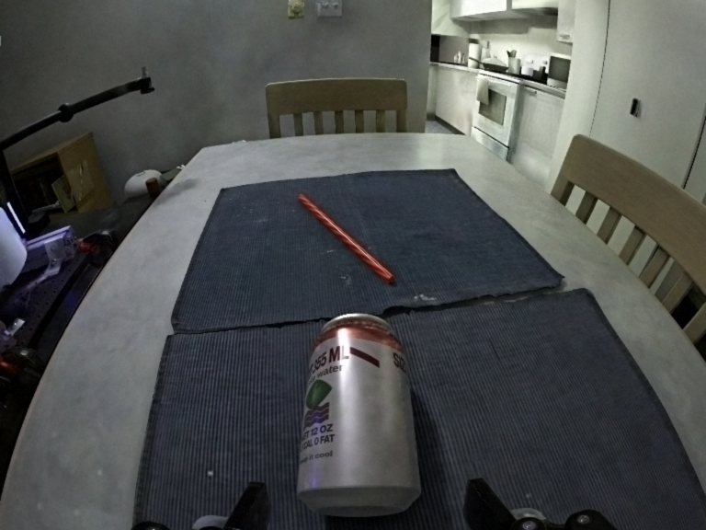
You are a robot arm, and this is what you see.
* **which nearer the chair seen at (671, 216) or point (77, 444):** Point (77, 444).
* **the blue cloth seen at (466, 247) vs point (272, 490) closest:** Point (272, 490).
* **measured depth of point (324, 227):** 40.9 cm.
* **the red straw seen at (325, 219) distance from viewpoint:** 41.1 cm.
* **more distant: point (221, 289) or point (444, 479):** Point (221, 289).
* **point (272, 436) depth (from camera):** 19.5 cm.
